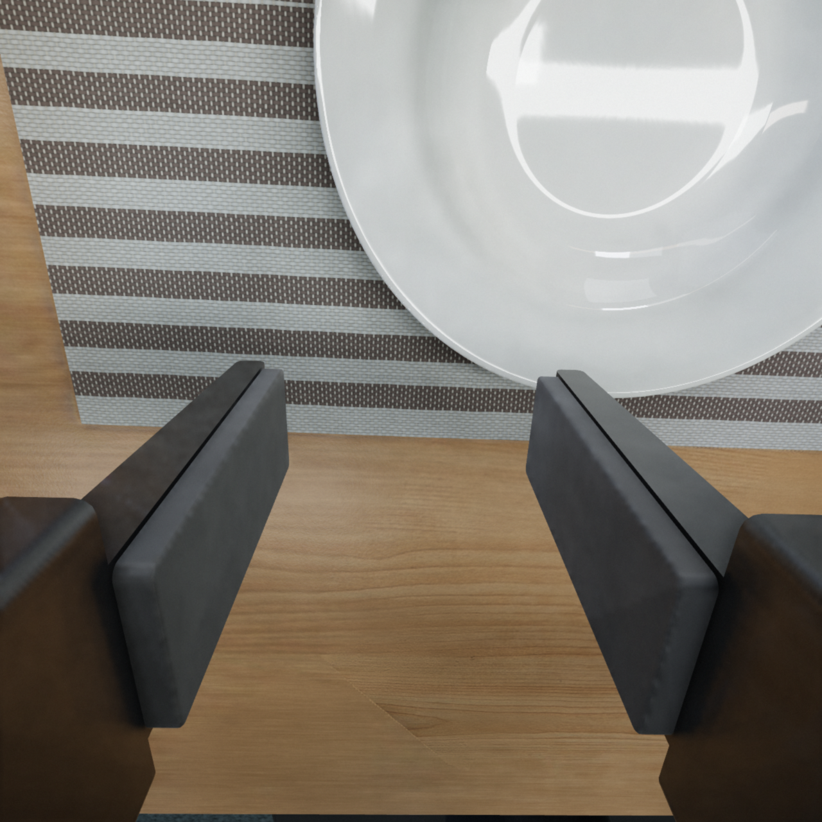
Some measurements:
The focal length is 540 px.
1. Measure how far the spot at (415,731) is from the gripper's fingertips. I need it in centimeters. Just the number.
31.8
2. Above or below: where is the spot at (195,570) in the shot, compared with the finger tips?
Below.
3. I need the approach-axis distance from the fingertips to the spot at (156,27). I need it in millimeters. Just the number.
141
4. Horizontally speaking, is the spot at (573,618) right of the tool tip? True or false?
True.
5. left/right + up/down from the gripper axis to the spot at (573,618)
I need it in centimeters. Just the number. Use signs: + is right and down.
[9.3, 18.8]
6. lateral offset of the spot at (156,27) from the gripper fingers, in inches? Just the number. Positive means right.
-3.4
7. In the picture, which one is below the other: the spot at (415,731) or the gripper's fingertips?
The spot at (415,731).
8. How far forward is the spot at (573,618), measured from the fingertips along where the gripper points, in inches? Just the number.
5.9
